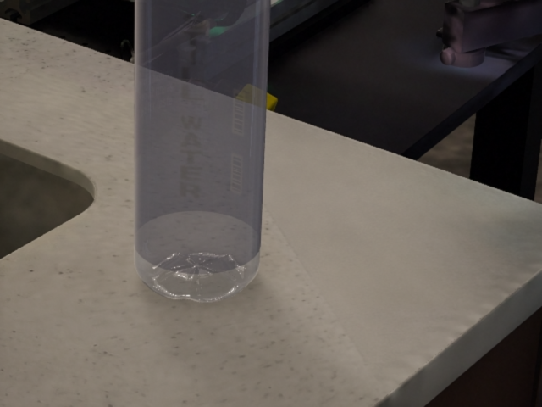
The water bottle @ (x=179, y=201) sits 97.5cm from the camera.
The camera depth at the spot at (x=403, y=273) is 105.3cm.
Weighing the spot at (x=80, y=75) against the spot at (x=362, y=83) for camera distance, the nearer is the spot at (x=80, y=75).
The Euclidean distance from the water bottle @ (x=179, y=201) to the spot at (x=281, y=178) measures 18.6cm.
Looking through the camera, the spot at (x=112, y=287) is about 102.7cm away.
From where the picture was taken, the spot at (x=281, y=178) is about 115.2cm away.
The estimated depth of the spot at (x=129, y=387) from the camera is 93.9cm.
The distance from the camera to the spot at (x=119, y=96) is 125.0cm.
